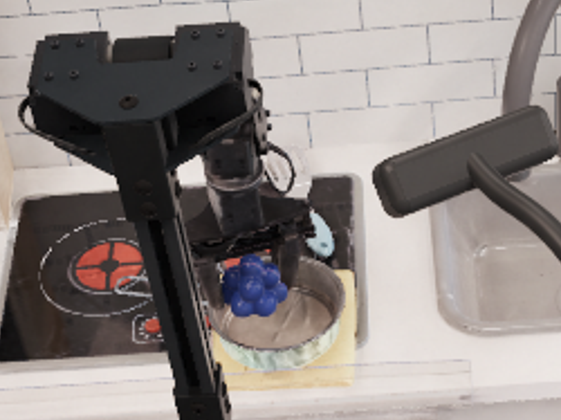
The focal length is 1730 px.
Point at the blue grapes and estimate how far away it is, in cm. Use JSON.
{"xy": [265, 293], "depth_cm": 119.4}
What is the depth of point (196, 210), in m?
1.36
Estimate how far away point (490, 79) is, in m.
1.36
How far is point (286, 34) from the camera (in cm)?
132.9
